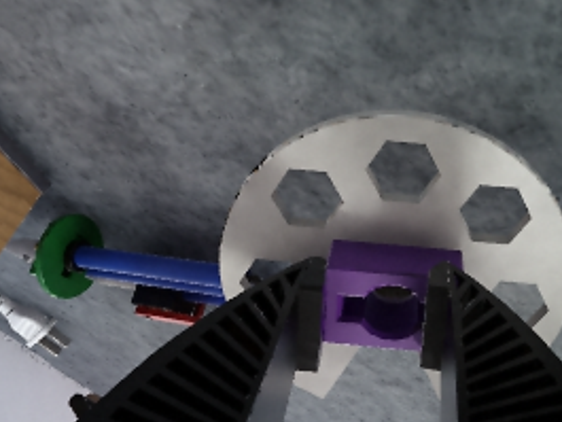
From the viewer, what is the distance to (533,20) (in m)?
0.152

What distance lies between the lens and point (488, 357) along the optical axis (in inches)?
3.50

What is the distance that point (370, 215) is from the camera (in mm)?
119

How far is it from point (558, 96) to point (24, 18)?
0.157 metres

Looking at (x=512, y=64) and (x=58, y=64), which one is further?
(x=58, y=64)

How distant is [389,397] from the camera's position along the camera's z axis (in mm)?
380

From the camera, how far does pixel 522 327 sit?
0.096 m

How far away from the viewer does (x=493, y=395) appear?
8.2 centimetres

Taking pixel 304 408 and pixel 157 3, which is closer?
pixel 157 3

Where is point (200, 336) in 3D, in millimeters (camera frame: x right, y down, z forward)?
(-10, 17, 97)

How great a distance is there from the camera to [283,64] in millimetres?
195

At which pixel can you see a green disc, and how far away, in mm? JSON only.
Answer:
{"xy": [49, 249], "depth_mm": 300}

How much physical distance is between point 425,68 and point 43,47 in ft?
0.403

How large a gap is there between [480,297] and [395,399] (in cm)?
29.2

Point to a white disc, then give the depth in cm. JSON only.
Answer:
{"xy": [463, 155], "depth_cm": 11.1}

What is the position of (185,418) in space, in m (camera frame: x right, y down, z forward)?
(-0.011, 0.024, 0.082)

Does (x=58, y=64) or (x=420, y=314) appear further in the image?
(x=58, y=64)

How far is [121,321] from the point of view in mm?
420

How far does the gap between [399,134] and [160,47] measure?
0.382 feet

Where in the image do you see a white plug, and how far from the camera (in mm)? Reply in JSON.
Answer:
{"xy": [28, 317], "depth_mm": 445}
